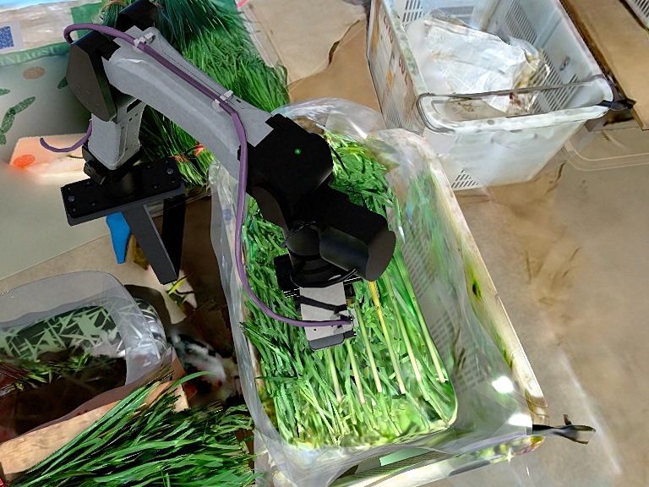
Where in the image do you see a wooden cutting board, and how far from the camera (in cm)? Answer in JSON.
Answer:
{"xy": [30, 453], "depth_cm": 71.9}

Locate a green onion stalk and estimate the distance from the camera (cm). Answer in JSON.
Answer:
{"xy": [400, 381], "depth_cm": 65.9}

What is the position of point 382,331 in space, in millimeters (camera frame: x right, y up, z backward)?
(84, -128, -718)

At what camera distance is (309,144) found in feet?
1.56

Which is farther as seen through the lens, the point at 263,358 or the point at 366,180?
the point at 366,180

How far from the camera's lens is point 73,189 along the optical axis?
89.2 cm

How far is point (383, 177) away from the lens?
3.045 ft

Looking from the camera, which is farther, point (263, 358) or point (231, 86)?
point (231, 86)

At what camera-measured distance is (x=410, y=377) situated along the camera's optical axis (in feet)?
2.33

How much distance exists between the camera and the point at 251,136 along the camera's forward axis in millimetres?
469

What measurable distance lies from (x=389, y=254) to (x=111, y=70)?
1.101ft

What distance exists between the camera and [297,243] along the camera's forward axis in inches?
21.15

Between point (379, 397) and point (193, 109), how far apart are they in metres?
0.44

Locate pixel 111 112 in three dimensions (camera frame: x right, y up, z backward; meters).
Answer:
(-0.238, 0.145, -0.552)

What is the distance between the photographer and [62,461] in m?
0.70

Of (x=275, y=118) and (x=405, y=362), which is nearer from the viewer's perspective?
(x=275, y=118)

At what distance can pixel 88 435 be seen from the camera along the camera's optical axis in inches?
28.48

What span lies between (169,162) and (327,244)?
1.794 feet

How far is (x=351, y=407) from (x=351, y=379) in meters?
0.04
